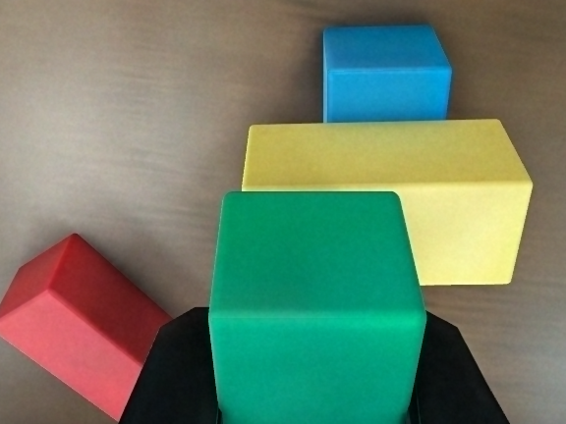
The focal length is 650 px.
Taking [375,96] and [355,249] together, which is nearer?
[355,249]

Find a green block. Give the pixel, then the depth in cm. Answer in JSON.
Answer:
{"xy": [279, 299], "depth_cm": 8.9}

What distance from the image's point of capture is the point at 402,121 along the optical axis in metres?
0.16

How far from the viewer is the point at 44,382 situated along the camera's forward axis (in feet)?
0.88

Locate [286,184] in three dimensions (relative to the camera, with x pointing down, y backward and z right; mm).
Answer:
(-6, -138, 1)

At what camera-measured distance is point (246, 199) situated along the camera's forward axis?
0.352 feet

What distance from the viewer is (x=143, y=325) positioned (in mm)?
226

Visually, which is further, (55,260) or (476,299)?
(476,299)

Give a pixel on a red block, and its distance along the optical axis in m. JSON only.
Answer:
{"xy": [75, 283], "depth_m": 0.207}

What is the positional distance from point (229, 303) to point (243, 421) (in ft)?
0.08

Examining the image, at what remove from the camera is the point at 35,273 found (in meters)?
0.21

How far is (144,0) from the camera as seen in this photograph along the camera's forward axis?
0.568 feet

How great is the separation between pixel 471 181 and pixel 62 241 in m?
0.14

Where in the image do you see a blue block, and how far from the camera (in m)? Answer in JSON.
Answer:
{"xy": [376, 55], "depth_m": 0.159}

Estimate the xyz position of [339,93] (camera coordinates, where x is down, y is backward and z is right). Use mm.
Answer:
(-29, -156, 14)

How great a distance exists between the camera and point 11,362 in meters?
0.26

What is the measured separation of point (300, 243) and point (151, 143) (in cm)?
11.2

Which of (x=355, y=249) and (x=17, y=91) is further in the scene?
(x=17, y=91)

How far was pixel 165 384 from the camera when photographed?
10.3cm

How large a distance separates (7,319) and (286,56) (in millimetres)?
119
